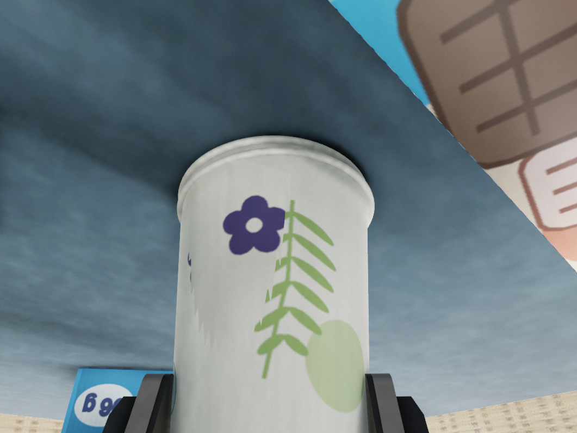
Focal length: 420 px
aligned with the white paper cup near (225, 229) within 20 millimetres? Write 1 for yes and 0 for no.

0

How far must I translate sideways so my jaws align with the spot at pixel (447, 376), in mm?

Close to 142 millimetres to the right.

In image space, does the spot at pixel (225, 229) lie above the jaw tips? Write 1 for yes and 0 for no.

1.

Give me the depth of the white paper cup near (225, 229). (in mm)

Its depth is about 119 millimetres.

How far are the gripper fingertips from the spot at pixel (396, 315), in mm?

It's 153 millimetres.

